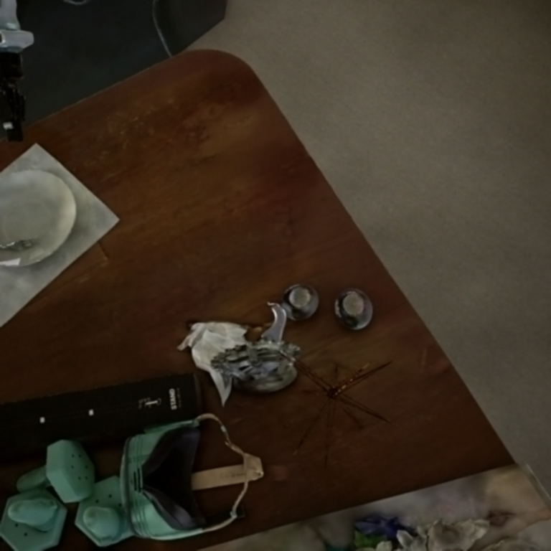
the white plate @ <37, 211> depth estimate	1.55 m
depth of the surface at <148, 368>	1.40 m
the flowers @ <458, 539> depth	1.17 m
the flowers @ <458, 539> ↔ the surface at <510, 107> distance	1.73 m
